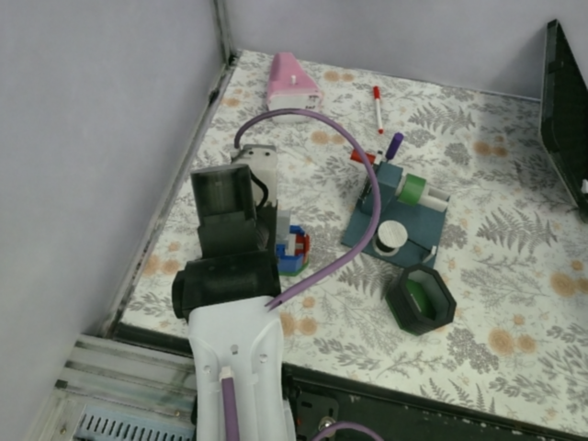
What's the distance from my viewpoint to the octagonal container located at column 406, row 293 (centimetres)? Round it. Digits only. -> 50
Less than 100 cm from the camera: is that where pixel column 340, row 64 is? Answer yes or no. -> yes
which is nearer, pixel column 524, row 194 or pixel column 202, row 437 -> pixel column 202, row 437
How far does pixel column 383, row 52 lie from the point of view of this shot (centimetres)? Round it. Digits only. -> 81
Give me the range from the camera to pixel column 194, row 279. (Unit: centimetres) Round it. Digits only. -> 25
